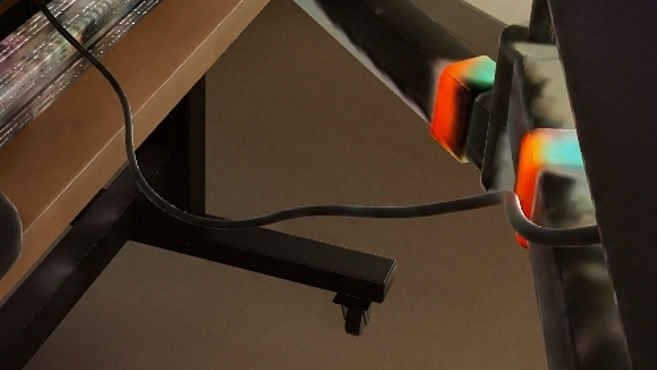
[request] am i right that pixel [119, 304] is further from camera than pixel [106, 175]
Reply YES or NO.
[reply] YES
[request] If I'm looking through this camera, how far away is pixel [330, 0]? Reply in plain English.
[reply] The camera depth at pixel [330, 0] is 51.2 centimetres.
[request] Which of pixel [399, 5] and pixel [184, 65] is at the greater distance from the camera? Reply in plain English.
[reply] Depth comparison of pixel [399, 5] and pixel [184, 65]: the farther is pixel [184, 65].
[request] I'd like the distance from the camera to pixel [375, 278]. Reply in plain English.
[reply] Measured from the camera, pixel [375, 278] is 177.7 centimetres away.
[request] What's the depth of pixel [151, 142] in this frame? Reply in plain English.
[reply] Looking through the camera, pixel [151, 142] is about 176.3 centimetres away.
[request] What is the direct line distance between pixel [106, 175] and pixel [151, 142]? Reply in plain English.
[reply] The segment joining pixel [106, 175] and pixel [151, 142] has a length of 89.5 centimetres.
